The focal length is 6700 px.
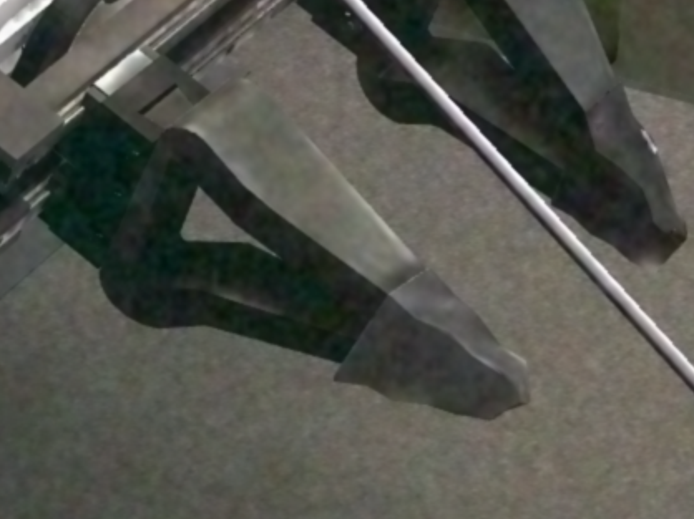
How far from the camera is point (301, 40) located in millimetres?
1706

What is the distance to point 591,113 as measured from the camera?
127.9 cm

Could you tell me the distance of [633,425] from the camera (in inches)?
61.09

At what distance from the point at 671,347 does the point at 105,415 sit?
894 millimetres

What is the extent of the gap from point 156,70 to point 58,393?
0.343 meters

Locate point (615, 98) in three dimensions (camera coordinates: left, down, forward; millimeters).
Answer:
(-51, -31, 1283)

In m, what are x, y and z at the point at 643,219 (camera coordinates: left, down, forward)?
(-0.057, -0.008, 1.280)

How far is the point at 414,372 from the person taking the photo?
1.243 meters

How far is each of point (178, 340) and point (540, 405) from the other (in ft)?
0.302

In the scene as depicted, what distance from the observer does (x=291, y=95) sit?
5.525 ft

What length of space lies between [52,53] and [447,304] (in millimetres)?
87

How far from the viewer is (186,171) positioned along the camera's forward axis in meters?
1.230

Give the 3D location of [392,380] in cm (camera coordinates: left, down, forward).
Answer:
(-0.8, 2.3, 124.6)

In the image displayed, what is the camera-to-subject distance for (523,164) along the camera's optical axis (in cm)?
129.7

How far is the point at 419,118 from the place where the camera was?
1.311 meters

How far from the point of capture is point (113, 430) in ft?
5.127
